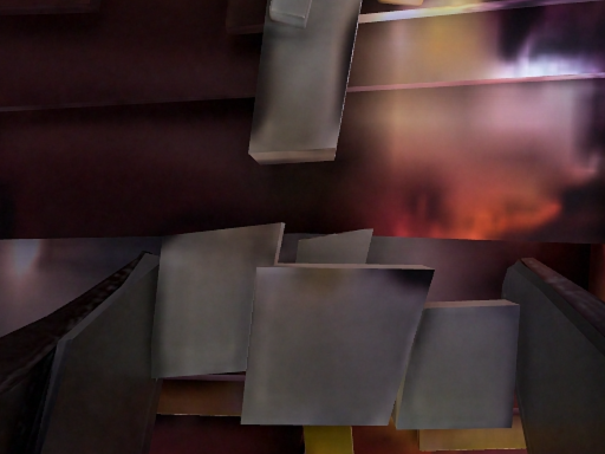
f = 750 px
Judging by eye, pixel (138,200) is 7 inches from the camera.
Pixel (137,294) lies at roughly 5 inches from the camera.
From the camera's viewpoint, the closer of pixel (537,31) and pixel (385,363) is pixel (385,363).
Relative to the camera, pixel (409,91) sits at a depth of 7 inches.
Along the camera's viewing axis, pixel (382,410) is 5 inches out.
From where the picture was taken, pixel (70,277) is about 8 inches away.
